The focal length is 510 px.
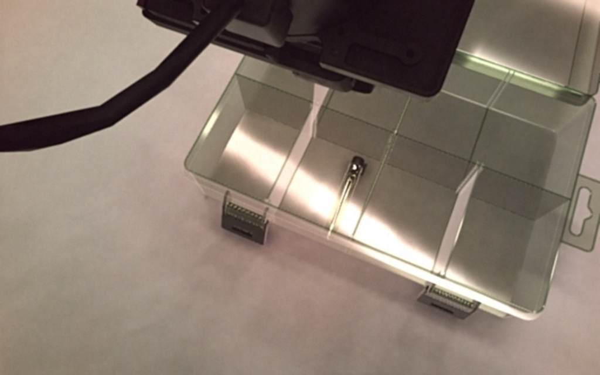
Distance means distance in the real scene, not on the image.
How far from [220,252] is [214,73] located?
4.73 inches

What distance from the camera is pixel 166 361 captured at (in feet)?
0.884

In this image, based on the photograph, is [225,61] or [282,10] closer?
[282,10]

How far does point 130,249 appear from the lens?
291 mm

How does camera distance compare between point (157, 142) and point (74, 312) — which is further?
point (157, 142)

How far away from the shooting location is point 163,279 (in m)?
0.285

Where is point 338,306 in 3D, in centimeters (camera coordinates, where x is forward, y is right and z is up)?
(28.0, 2.1, -6.5)

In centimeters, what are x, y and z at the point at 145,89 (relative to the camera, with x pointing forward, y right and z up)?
(9.1, -2.8, 1.8)

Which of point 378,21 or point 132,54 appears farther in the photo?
point 132,54

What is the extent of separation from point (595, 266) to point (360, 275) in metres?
0.132

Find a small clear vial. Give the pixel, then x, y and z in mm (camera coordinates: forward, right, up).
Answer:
(347, 183), at (294, 27, 3)

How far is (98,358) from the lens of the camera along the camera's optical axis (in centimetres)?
27.0

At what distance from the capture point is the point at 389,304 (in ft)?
0.919

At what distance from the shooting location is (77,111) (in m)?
0.085

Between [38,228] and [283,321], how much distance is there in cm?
15.2

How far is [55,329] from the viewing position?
0.903 feet

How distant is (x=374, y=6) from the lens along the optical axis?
0.143 metres

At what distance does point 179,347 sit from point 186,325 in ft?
0.039
